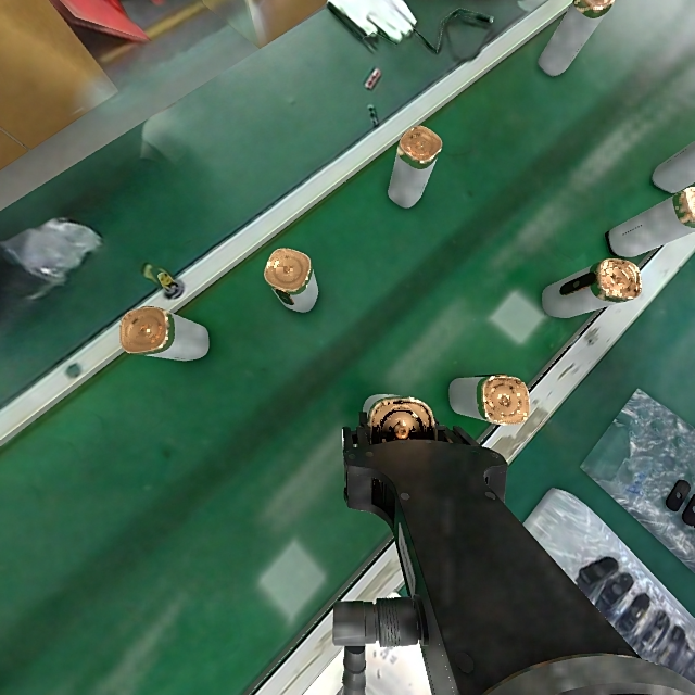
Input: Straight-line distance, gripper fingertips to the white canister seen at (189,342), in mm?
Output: I estimate 252 mm.
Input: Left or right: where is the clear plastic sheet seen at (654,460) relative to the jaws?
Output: Confirmed: right.
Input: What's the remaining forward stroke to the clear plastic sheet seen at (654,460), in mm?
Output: Estimated 73 mm.
